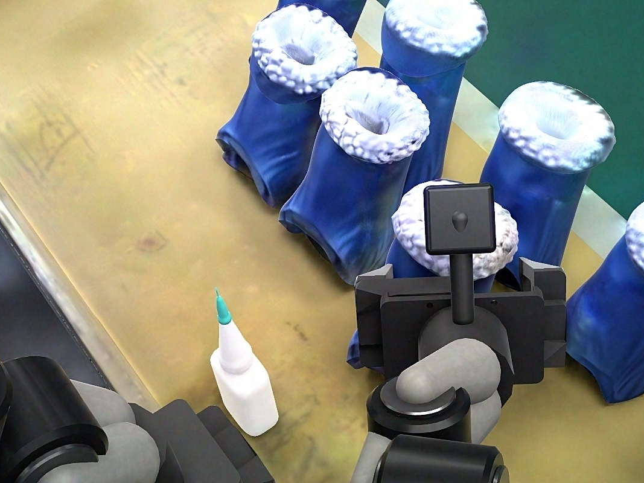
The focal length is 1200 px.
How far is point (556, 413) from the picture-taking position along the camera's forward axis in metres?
0.909

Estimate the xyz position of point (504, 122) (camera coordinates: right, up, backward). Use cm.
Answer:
(13.3, 8.6, -87.2)

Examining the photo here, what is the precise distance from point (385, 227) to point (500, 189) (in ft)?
0.351

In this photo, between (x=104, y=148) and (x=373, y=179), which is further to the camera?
(x=104, y=148)

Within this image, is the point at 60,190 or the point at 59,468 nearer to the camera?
the point at 59,468

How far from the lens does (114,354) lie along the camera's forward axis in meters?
0.977

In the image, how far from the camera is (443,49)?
0.930m

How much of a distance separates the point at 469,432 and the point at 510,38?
589 millimetres

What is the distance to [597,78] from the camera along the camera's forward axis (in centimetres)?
111.9

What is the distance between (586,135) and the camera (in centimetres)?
86.9

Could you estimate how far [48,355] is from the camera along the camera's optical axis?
1955 mm

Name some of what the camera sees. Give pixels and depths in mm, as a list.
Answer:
- white glue bottle (241, 391): 868 mm

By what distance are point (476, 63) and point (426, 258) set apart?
392 mm

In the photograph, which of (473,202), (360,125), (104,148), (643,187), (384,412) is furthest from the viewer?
(104,148)

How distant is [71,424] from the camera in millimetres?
523

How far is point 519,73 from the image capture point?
1.131m

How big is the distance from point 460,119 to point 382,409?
48.9 cm

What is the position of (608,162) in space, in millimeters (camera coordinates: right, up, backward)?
(253, 70, -1058)
